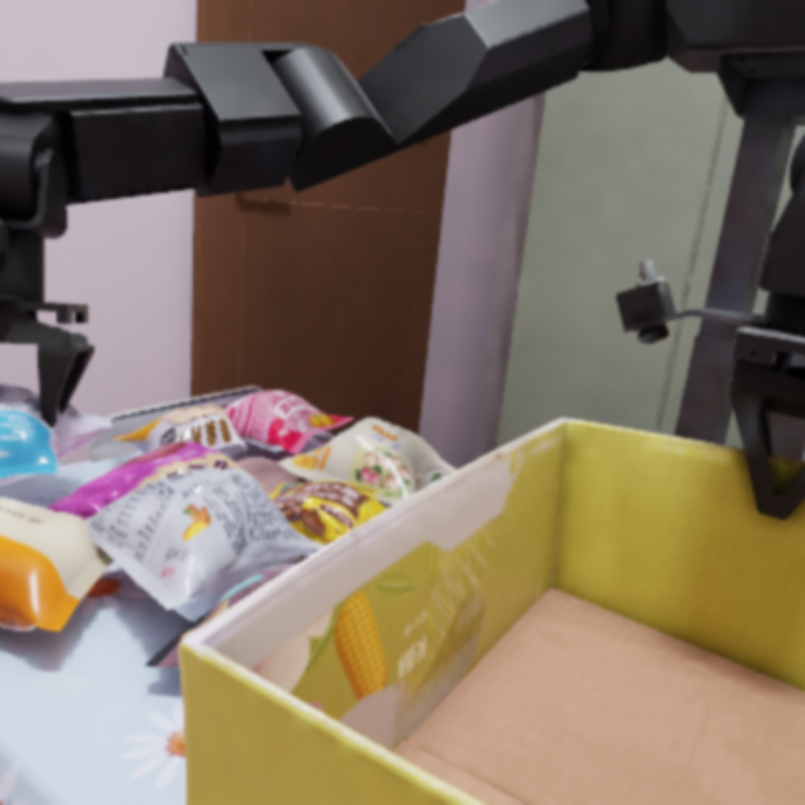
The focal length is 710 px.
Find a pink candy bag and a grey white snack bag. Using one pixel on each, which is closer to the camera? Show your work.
Pink candy bag: pixel (254, 418), depth ≈ 65.9 cm
Grey white snack bag: pixel (183, 564), depth ≈ 37.0 cm
Depths: 37.0 < 65.9
Closer: grey white snack bag
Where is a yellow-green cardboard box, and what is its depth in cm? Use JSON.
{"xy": [638, 527], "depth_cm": 42.8}
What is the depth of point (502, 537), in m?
0.381
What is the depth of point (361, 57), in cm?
149.7
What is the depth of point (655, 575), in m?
0.428
